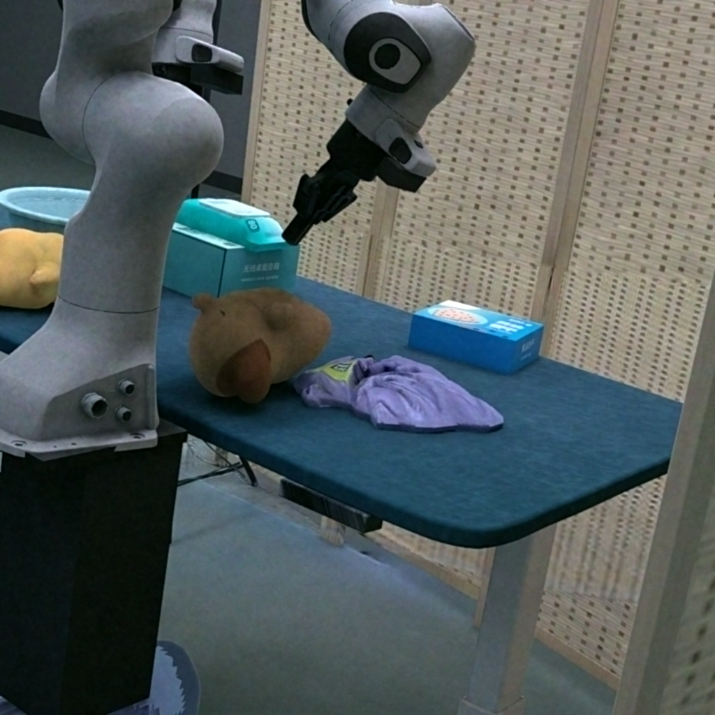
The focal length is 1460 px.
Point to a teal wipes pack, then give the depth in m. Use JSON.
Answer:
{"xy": [251, 231], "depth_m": 2.216}

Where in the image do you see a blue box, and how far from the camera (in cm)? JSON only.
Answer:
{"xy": [447, 324], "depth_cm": 212.7}

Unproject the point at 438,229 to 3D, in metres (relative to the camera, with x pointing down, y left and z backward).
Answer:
(-0.260, -0.164, -2.967)

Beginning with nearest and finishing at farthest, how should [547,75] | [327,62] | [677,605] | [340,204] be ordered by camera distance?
[677,605] → [340,204] → [547,75] → [327,62]

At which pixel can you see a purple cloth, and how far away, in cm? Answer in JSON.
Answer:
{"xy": [423, 396], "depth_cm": 181.8}

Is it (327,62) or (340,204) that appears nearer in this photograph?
(340,204)

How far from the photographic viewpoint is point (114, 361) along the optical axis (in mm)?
1548

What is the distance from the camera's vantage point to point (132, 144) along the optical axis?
4.754 feet

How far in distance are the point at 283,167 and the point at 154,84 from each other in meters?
1.872

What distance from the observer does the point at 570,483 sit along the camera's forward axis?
1.694 meters

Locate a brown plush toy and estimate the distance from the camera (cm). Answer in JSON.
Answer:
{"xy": [267, 329], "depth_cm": 179.0}

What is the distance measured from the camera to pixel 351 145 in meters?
1.803

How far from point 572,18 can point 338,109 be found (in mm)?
666

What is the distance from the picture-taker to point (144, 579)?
1.667 meters

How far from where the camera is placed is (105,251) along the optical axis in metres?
1.522

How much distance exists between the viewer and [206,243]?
7.268 ft

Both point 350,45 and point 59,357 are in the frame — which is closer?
point 59,357

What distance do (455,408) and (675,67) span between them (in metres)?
0.988

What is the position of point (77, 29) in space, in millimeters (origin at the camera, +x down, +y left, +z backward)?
(-329, 281, -1465)

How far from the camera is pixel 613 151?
263.2cm

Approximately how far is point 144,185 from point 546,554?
0.767 meters
